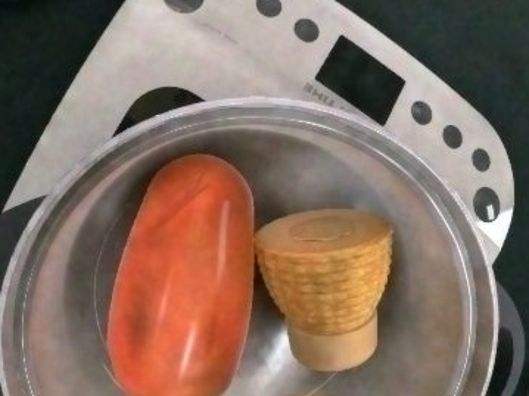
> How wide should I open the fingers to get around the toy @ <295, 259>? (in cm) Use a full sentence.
The width of the toy @ <295, 259> is 3 cm.
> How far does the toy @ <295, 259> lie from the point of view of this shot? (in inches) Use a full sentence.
The estimated depth of the toy @ <295, 259> from the camera is 5 in.
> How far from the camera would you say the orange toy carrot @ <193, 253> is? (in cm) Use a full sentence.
The range from the camera to the orange toy carrot @ <193, 253> is 12 cm.
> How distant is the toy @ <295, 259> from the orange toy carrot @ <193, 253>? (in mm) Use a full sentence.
The orange toy carrot @ <193, 253> and the toy @ <295, 259> are 24 mm apart.
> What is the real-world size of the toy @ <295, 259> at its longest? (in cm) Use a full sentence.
At its longest, the toy @ <295, 259> measures roughly 5 cm.
